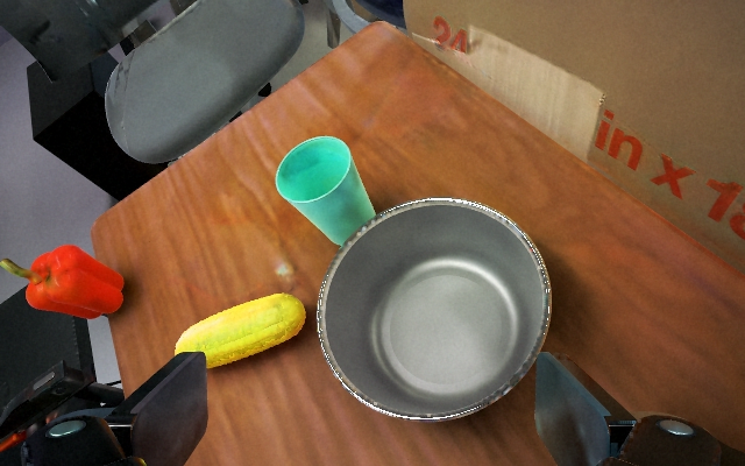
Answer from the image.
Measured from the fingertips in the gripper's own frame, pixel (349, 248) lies 13 millimetres to the left, 18 millimetres up and 133 millimetres forward.
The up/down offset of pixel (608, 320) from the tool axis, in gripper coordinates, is 18 millimetres down.
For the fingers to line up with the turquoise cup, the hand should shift 26 millimetres to the left.
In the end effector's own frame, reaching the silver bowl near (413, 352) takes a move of 24 millimetres to the right, 43 millimetres down and 130 millimetres forward.
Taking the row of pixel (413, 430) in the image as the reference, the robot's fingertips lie above it.
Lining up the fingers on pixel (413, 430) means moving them 23 millimetres to the right and 78 millimetres down.
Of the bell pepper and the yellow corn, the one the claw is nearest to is the yellow corn.
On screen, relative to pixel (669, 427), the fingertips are higher.
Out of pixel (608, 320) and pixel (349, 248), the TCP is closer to pixel (349, 248).
